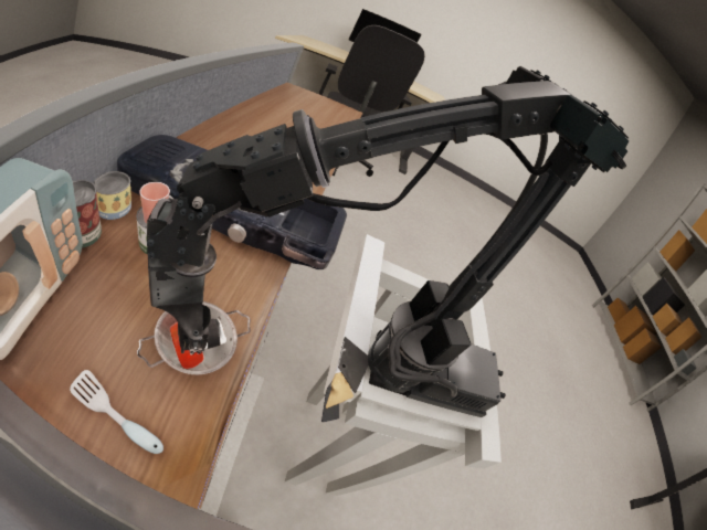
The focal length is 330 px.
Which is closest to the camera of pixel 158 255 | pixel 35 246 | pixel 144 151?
pixel 158 255

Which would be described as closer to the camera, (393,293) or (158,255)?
(158,255)

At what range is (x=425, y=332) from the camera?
15.23 inches

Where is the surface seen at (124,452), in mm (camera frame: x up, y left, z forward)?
(-192, 235, 236)

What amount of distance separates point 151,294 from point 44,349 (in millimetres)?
222

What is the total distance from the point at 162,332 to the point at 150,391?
0.230ft

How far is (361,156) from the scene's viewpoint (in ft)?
0.624

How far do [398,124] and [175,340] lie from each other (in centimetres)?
31.0

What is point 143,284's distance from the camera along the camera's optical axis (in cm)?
37.9

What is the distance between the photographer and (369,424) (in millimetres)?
427

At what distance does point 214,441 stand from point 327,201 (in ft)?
0.906

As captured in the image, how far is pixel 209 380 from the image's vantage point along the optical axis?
0.337 meters

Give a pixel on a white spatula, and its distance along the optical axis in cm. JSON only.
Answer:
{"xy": [139, 433], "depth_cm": 25.1}

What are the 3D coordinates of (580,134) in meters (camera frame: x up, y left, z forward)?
(0.079, -0.138, 0.152)

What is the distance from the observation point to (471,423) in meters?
0.422

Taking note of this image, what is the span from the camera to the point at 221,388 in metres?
0.338

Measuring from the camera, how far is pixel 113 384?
0.277 m
